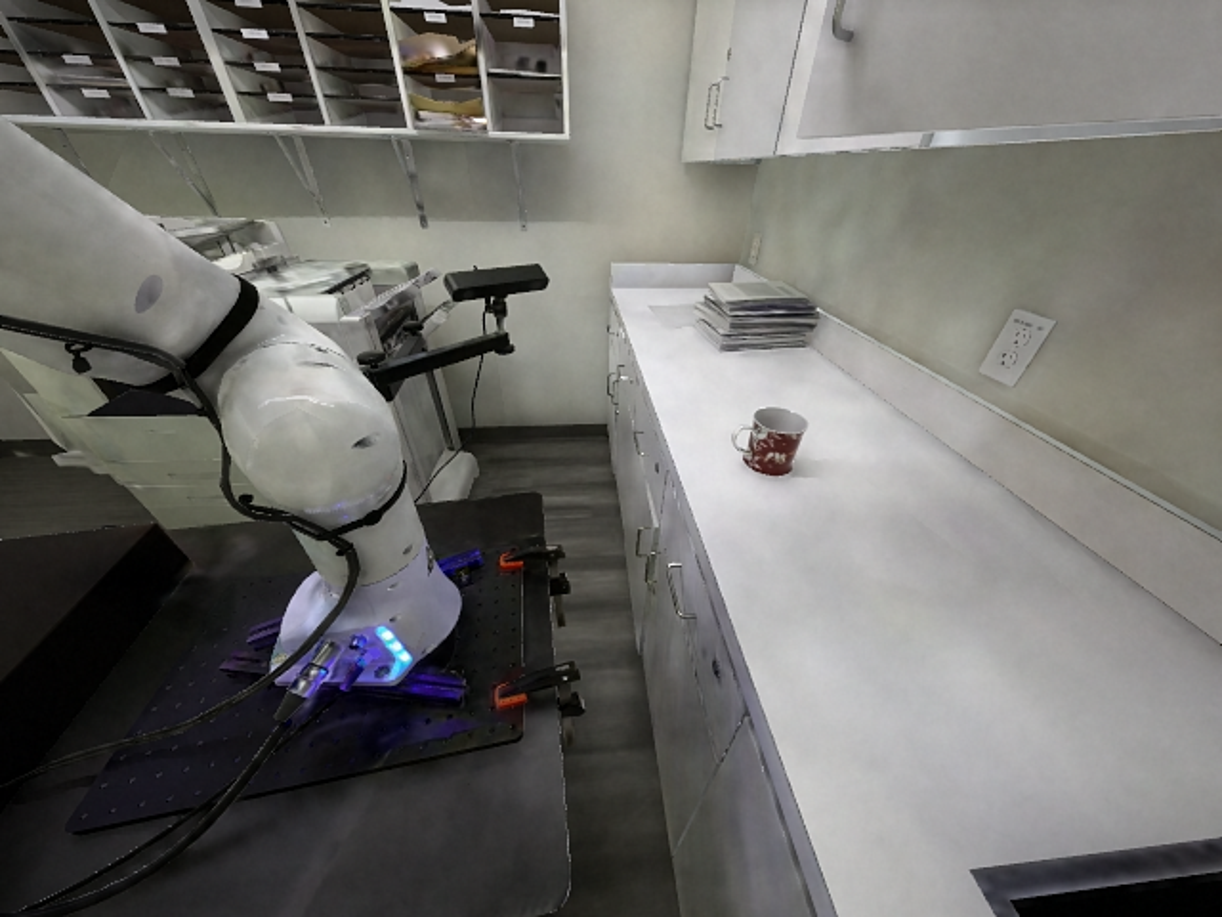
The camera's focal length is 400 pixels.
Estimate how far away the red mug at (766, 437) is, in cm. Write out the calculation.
Actual size ~ 12.9 cm
Edges: (755, 471), (778, 407)
Size in the image = sqrt((778 - 755)**2 + (471 - 407)**2) = 68 px
Depth = focal length * actual size / size in the image = 400 * 12.9 / 68 = 75.9 cm
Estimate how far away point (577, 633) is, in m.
1.381
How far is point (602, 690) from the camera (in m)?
1.231
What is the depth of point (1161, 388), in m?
0.537
